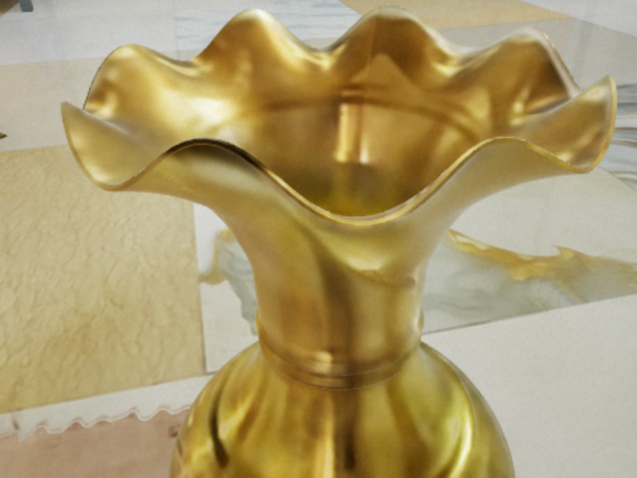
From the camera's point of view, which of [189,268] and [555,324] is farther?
[189,268]

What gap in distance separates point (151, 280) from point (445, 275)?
32.7 centimetres

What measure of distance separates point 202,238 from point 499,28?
1.290 meters

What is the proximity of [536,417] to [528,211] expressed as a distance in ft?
1.124

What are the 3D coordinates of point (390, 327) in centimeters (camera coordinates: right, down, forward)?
(1.7, 2.1, 13.2)

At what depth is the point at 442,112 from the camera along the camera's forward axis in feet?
0.476

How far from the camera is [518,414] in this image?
0.447 meters

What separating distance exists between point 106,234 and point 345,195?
604 mm

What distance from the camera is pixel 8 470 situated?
0.411 meters

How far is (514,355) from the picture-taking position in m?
0.503

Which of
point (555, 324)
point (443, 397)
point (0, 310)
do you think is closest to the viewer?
point (443, 397)

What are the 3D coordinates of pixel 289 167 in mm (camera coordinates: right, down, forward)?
(-8, -20, 155)

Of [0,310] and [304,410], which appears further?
[0,310]

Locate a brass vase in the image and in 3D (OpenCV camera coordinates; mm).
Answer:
(378, 128), at (17, -31, 154)

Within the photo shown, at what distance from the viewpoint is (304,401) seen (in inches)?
5.66

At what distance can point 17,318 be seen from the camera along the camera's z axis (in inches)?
22.19

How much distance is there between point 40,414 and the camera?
458 mm

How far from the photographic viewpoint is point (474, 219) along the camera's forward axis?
0.705m
